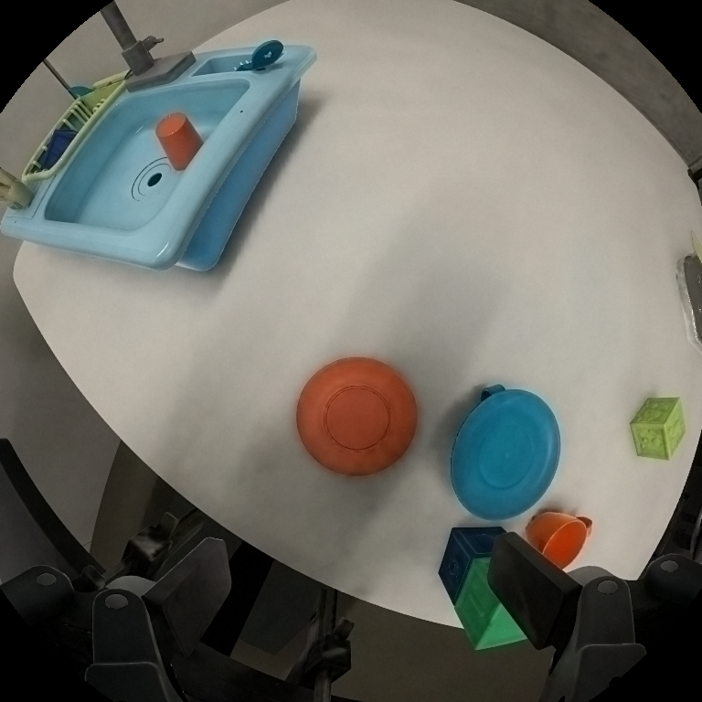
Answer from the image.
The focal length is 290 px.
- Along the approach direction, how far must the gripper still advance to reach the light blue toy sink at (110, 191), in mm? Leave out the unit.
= 95
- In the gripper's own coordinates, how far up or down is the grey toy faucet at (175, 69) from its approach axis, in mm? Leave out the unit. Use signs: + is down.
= -364
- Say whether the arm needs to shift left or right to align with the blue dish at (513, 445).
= right
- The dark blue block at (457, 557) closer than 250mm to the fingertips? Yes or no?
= yes
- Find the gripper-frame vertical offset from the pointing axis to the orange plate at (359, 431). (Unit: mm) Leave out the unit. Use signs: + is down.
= -26
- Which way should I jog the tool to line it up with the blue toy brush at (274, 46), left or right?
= left
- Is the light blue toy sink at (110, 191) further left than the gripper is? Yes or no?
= yes
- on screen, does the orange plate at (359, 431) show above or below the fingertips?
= above
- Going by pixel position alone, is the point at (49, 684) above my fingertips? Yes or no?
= no
